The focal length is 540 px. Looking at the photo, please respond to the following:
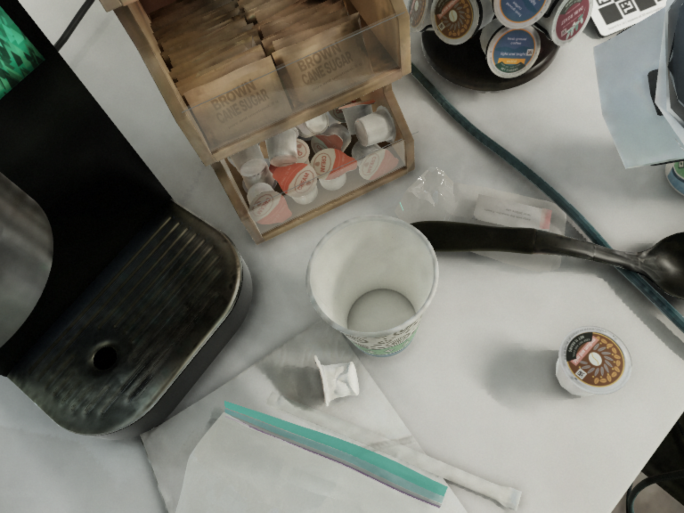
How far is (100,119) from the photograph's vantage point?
39.6 centimetres

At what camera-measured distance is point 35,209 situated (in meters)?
0.293

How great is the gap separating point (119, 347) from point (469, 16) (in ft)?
1.345

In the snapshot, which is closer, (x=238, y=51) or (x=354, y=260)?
(x=238, y=51)

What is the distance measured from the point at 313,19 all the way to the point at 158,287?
0.248 m

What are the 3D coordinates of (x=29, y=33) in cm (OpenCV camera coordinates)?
(-18.6, -13.3, 32.7)

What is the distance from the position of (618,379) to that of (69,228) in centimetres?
42.2

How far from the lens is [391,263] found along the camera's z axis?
0.427 m

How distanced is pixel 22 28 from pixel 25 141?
71mm

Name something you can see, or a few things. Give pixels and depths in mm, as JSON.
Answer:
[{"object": "wooden condiment organizer", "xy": [362, 69], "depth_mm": 386}, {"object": "cup", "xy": [368, 297], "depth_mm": 465}]

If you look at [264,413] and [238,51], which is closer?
[238,51]

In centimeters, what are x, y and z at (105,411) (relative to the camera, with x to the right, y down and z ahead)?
(-18.1, 11.9, 41.9)

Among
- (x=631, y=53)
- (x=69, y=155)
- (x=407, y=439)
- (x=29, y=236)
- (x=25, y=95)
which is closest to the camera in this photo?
(x=631, y=53)

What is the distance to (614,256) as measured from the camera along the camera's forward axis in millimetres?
440

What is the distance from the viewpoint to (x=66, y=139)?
38.2cm

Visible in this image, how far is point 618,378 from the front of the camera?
37.7 cm

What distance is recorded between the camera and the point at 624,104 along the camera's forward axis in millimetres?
256

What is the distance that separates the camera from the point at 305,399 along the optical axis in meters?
0.441
